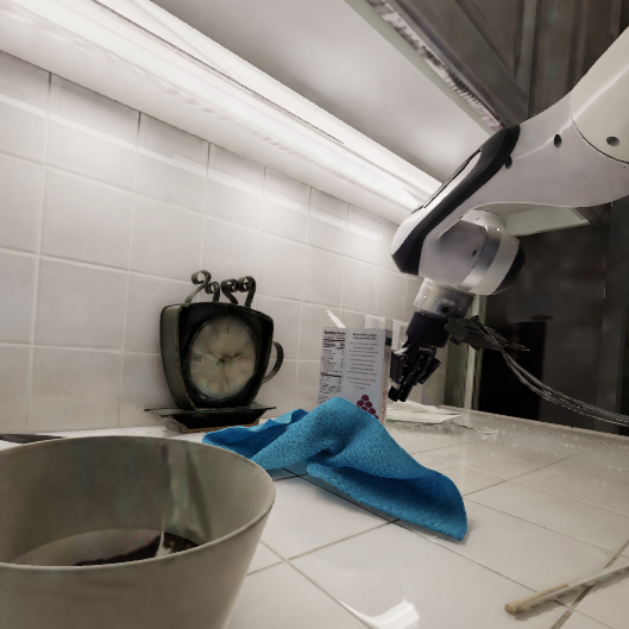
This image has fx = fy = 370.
I'd like the distance from the camera to the dark green clock seen at x=228, y=346.
1. 0.989 metres 2. 0.546 metres
2

I'd like the distance from the camera to the blue cloth seen at x=404, y=494.
1. 0.155 metres 2. 0.340 metres 3. 0.071 metres
2

I'd like the distance from the camera to the bowl seen at x=142, y=592.
1. 0.089 metres 2. 0.164 metres 3. 0.048 metres 4. 0.026 metres
1

I'd like the distance from the camera to pixel x=484, y=199.
1. 0.223 metres 2. 0.473 metres
2

I'd like the distance from the camera to pixel x=77, y=455.
1. 0.088 metres 2. 0.189 metres
2

I'd like the distance from the camera to pixel x=571, y=46.
1. 0.405 metres 2. 0.102 metres 3. 0.203 metres 4. 0.808 metres
4

If you stretched a string from the blue cloth seen at x=404, y=494 straight to the dark green clock seen at x=228, y=346, how long would it be?
1. 0.875 metres 2. 0.530 metres 3. 0.321 metres
3

